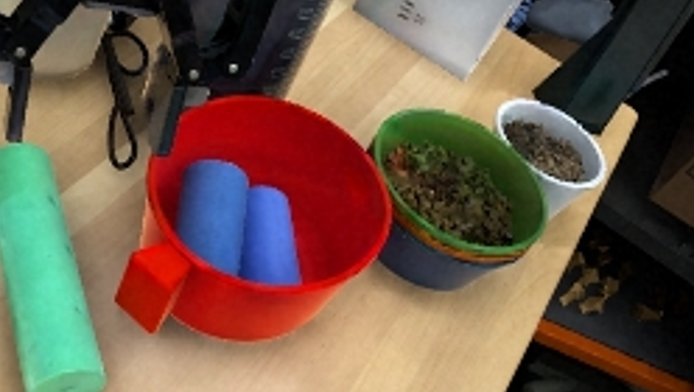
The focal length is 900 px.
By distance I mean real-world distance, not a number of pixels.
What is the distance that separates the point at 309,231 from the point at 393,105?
18.1 centimetres

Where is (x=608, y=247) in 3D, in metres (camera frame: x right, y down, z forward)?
(0.396, 0.078, 1.450)

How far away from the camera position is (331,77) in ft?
2.380

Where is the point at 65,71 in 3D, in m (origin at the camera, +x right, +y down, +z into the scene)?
(-0.192, -0.085, 0.596)

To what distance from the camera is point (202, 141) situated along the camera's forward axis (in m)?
0.546

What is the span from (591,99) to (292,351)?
385 millimetres

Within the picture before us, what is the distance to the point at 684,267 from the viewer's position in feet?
4.066

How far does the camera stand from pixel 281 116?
1.835 ft

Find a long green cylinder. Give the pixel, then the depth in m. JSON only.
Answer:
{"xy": [40, 261], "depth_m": 0.461}

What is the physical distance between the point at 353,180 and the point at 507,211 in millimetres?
128

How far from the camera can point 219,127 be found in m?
0.547

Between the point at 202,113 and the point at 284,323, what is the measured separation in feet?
0.430

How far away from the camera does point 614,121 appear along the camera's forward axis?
33.16 inches

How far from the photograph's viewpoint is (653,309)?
143.9cm

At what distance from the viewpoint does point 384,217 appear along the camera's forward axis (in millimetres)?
526
